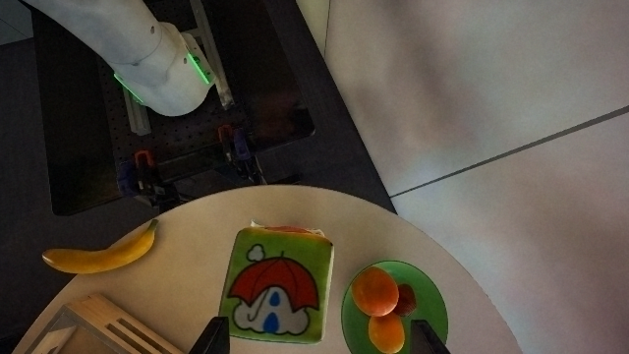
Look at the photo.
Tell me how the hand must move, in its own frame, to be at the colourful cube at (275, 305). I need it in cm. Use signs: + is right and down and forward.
-3.2, 2.2, 4.2
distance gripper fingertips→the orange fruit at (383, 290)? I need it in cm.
23.5
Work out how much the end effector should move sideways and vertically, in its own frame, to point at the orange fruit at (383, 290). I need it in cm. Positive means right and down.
9.7, 10.2
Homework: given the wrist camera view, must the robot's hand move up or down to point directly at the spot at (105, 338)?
down
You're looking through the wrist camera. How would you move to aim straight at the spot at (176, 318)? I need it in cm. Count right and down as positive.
-23.8, 18.0
